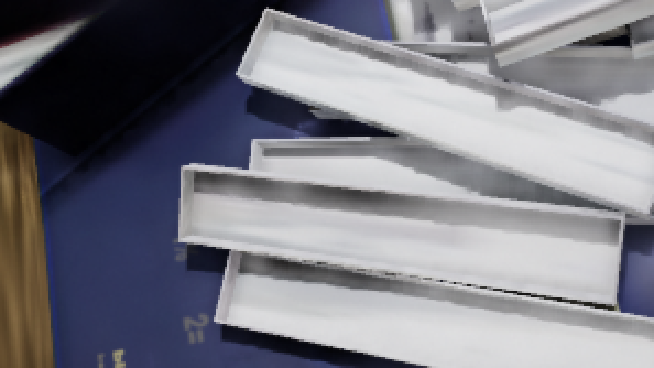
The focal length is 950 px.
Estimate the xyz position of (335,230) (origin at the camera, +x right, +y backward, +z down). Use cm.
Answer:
(0.6, -65.8, 3.2)

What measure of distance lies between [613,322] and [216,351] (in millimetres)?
271

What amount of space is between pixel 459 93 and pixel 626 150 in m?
0.12

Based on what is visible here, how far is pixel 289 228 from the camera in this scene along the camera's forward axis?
669 mm

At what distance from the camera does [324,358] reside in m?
0.65

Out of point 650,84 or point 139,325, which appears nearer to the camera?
point 650,84

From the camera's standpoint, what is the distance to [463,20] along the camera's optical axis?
26.87 inches

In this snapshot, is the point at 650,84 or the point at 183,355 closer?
the point at 650,84

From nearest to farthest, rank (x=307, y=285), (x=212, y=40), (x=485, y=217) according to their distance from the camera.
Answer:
(x=485, y=217) < (x=307, y=285) < (x=212, y=40)

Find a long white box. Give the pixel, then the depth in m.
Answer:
[415,93], 0.659 m

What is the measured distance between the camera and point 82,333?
722mm

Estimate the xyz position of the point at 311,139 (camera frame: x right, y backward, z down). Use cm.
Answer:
(-1.1, -67.8, -3.1)

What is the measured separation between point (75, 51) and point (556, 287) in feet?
1.19

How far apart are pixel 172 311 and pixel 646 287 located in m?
0.33

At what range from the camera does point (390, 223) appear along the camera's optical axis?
644 millimetres

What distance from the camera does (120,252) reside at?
0.73 meters

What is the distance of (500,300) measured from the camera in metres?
0.62

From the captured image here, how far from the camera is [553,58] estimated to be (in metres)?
0.65
